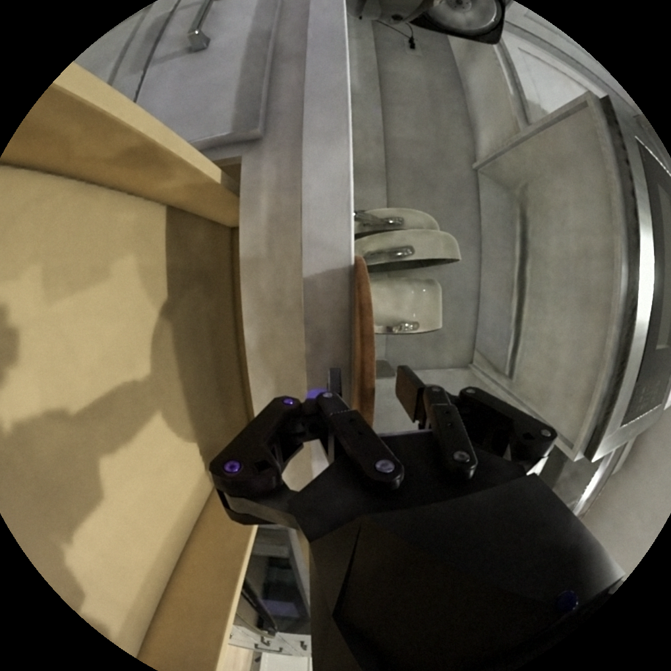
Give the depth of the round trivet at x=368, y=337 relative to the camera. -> approx. 145 millimeters
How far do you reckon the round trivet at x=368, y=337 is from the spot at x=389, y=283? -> approx. 428 millimeters
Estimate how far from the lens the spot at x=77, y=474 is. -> approx. 93 millimeters
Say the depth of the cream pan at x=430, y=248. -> approx. 486 millimeters
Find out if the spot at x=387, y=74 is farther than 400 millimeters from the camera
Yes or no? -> yes
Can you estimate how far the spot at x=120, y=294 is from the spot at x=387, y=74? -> approx. 1132 millimeters
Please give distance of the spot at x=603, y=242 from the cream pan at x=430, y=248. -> approx. 381 millimeters
